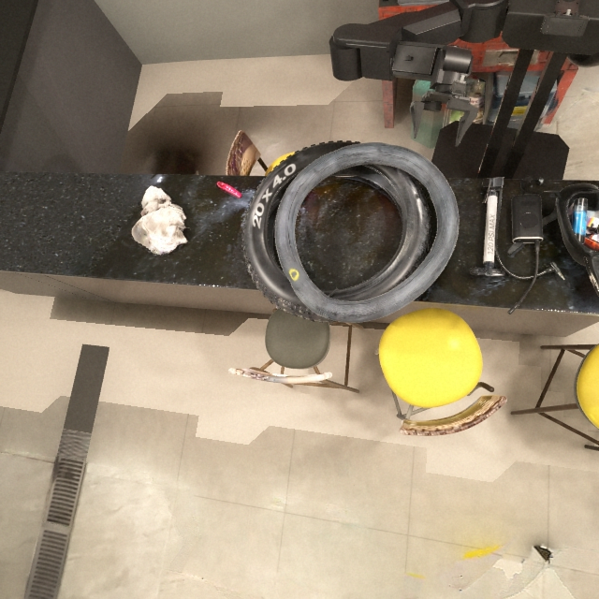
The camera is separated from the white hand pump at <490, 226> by 1.35m.
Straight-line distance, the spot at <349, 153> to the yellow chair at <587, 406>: 1.11m.
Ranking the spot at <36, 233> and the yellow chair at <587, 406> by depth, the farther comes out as the spot at <36, 233>.
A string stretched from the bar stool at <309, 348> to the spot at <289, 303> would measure 0.40m.
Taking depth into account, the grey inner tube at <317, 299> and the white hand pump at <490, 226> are 0.55m apart.
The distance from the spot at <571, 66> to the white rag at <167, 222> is 1.89m.
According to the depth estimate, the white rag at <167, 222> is 1.58m from the camera.
